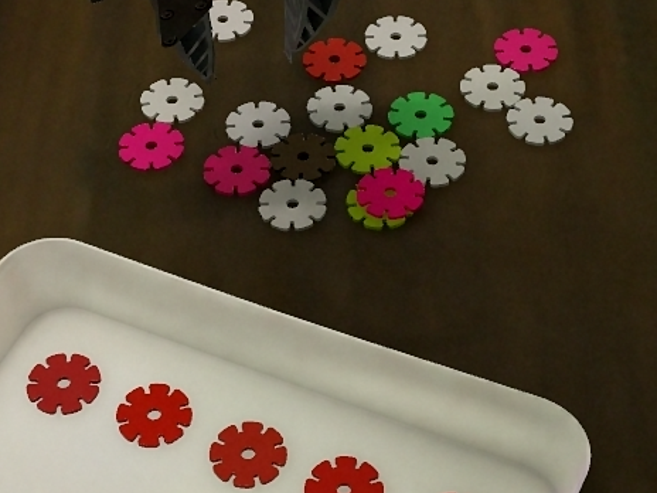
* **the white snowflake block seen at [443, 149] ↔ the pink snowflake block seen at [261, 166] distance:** 3 inches
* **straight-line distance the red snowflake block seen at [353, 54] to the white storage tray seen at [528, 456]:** 10 inches
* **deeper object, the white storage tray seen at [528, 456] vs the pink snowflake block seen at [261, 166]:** the pink snowflake block
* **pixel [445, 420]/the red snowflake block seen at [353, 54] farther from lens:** the red snowflake block seen at [353, 54]
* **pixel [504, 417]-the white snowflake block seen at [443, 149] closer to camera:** pixel [504, 417]
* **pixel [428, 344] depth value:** 28 inches
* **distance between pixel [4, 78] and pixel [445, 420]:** 12 inches
